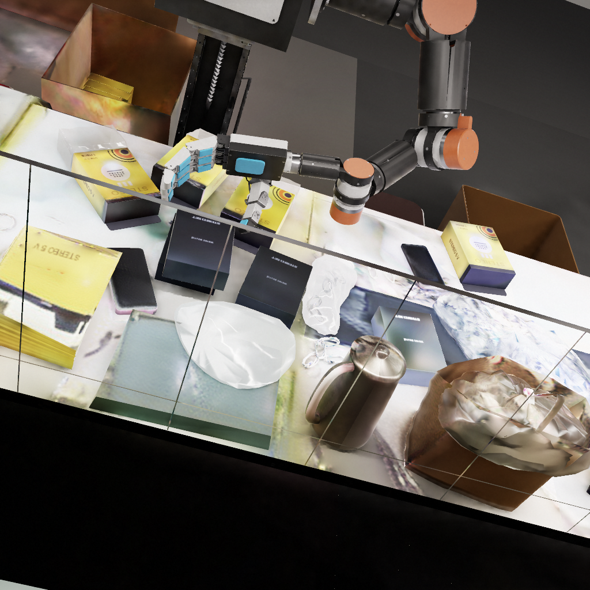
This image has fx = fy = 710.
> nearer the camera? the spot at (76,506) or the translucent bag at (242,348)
the translucent bag at (242,348)
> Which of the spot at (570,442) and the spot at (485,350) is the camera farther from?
the spot at (485,350)
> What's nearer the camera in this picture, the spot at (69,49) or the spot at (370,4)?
the spot at (370,4)
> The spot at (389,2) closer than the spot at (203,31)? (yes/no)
yes
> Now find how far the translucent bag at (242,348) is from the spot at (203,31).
3.1 feet
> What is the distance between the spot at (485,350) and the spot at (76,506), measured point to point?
3.6 feet
